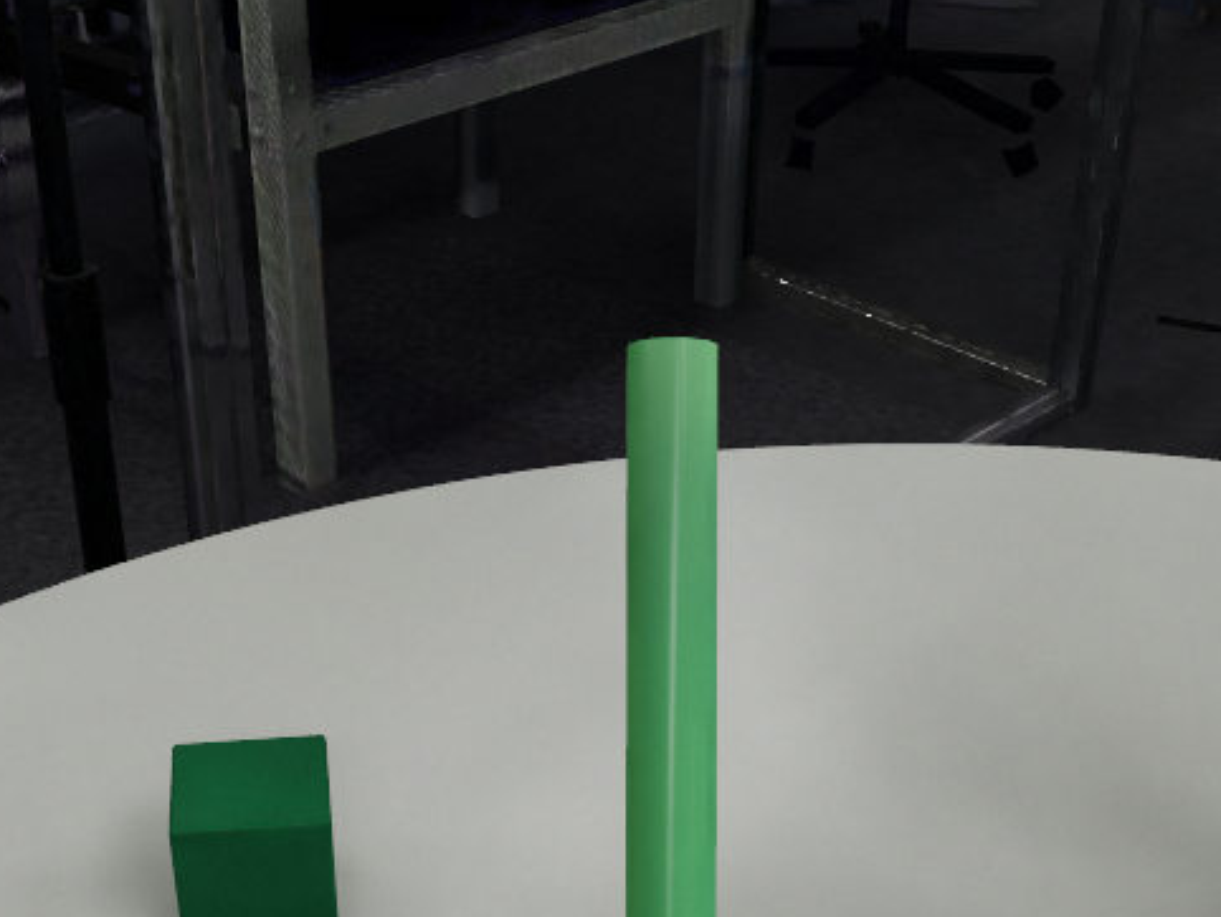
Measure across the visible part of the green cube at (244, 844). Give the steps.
Real span ≈ 5.0 cm
Edges: (170, 850), (333, 838)
Span in pixels = √((333 - 170)² + (850 - 838)²) = 163 px
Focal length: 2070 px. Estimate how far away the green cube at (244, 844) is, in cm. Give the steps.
Depth = focal length · real span / span in pixels = 2070 · 5.0 / 163 = 63.5 cm
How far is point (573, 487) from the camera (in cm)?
93.2
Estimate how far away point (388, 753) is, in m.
0.76
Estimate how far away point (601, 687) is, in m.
0.80
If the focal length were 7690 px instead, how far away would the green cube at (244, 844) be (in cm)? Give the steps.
Depth = focal length · real span / span in pixels = 7690 · 5.0 / 163 = 235.9 cm
